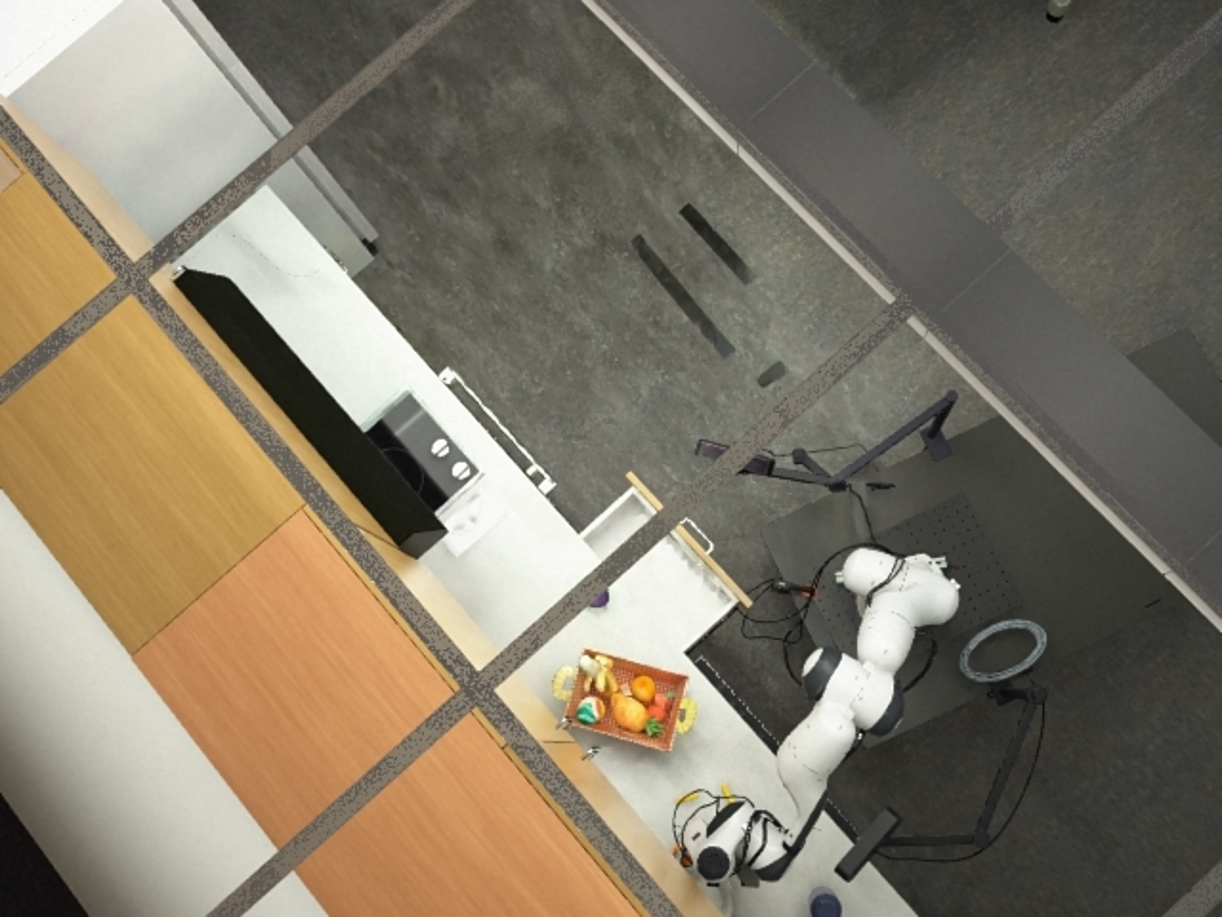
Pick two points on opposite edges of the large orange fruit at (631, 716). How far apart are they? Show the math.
Physical size ~ 14.0 cm
Edge pixels: (611, 698), (655, 737)
Size in the image = sqrt((655 - 611)**2 + (737 - 698)**2) = 59 px
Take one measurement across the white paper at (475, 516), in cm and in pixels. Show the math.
Physical size ~ 17.3 cm
Edge pixels: (444, 548), (494, 498)
Size in the image = sqrt((494 - 444)**2 + (548 - 498)**2) = 71 px
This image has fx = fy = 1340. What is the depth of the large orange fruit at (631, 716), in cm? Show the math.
Distance from the camera = focal length * physical size / size in the image = 1340 * 14.0 / 59 = 318.0 cm
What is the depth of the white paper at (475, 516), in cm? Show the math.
Distance from the camera = focal length * physical size / size in the image = 1340 * 17.3 / 71 = 326.5 cm
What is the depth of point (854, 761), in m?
3.962
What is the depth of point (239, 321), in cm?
274.1
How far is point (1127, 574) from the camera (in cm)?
327.5
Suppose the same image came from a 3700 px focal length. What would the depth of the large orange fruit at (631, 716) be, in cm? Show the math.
Distance from the camera = focal length * physical size / size in the image = 3700 * 14.0 / 59 = 878.0 cm
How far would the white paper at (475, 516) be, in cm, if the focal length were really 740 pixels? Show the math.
Distance from the camera = focal length * physical size / size in the image = 740 * 17.3 / 71 = 180.3 cm
